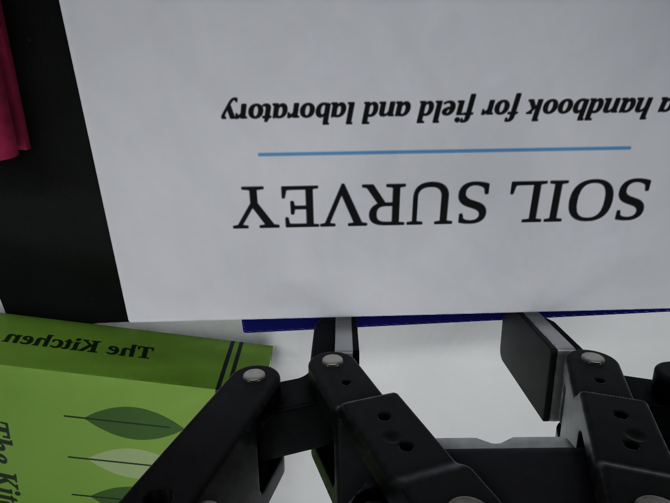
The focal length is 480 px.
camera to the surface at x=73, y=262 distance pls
262 millimetres

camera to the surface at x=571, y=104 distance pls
117 millimetres

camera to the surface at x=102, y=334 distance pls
269 millimetres

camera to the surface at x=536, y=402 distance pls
136 millimetres

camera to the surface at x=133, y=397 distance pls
246 millimetres

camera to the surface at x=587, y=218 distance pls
129 millimetres

